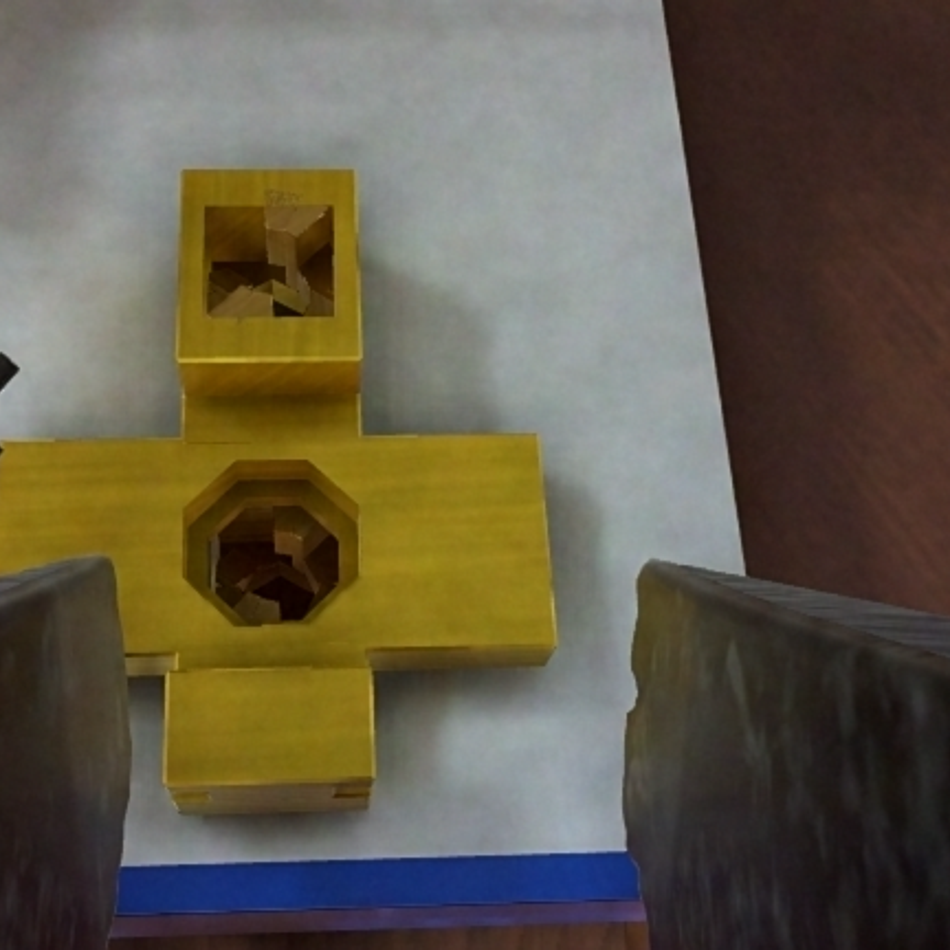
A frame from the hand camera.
Is the point at x=273, y=630 beyond where the jaws end up after a 7.1 centimetres advance along their pointing direction? True or false?
=> false
Is the yellow cross-shaped block at x=482, y=539 beyond where the jaws end up after a 2.5 centimetres advance along their pointing direction? True or false?
=> true
Report fingertip-to-point at x=350, y=669 range. Spell it out.
=> three centimetres
What lateral offset separates the point at x=273, y=630 from the gripper's fingertips? Spell it out.
=> left by one centimetre
